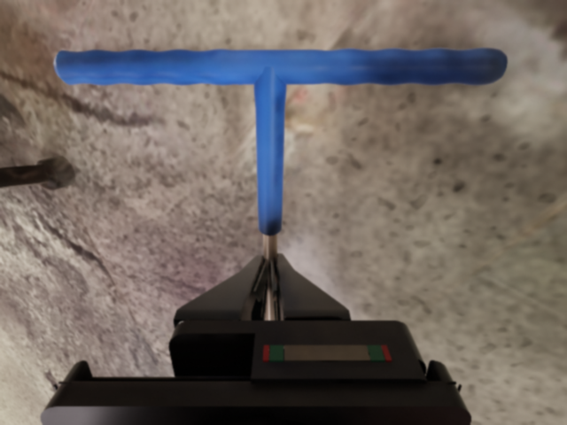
### How far off is pixel (196, 98) from whoever took this picture?
Maybe 223 mm.

### How far off is pixel (436, 5) from whoever took this picture?
Maybe 154 mm.

### How far off is pixel (519, 413) from whoever took this picture?
Maybe 215 mm.

### How far off is pixel (404, 30) from whoever took this picture?
Maybe 163 mm.

### How far off is pixel (238, 65) from whoever took this picture?
Maybe 130 mm.

### How far off is pixel (234, 240) from whoever took this picture?
Maybe 256 mm.

